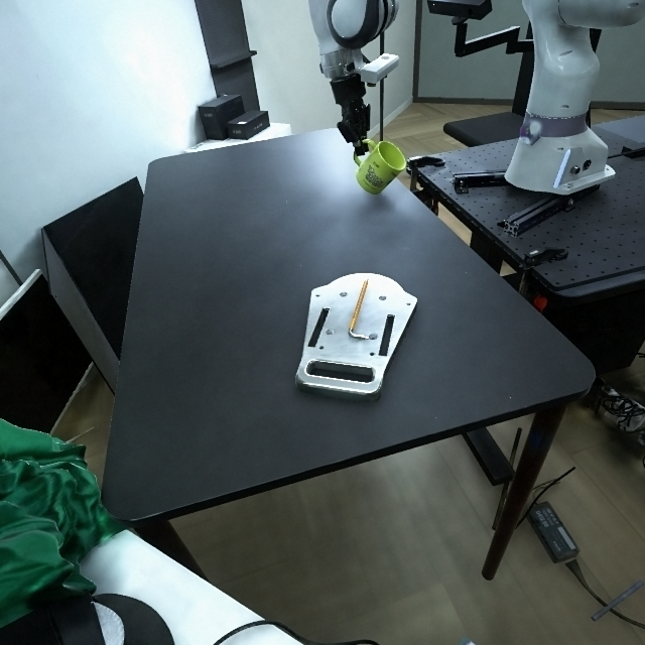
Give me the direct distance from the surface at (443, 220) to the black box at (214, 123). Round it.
1.4 meters.
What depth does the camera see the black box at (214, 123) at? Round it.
1.9 meters.
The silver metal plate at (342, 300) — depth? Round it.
0.7 meters.
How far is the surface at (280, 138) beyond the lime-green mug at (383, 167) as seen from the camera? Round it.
0.5 meters.
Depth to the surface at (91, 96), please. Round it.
1.5 meters.
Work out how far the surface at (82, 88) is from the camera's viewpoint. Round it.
1.4 meters.
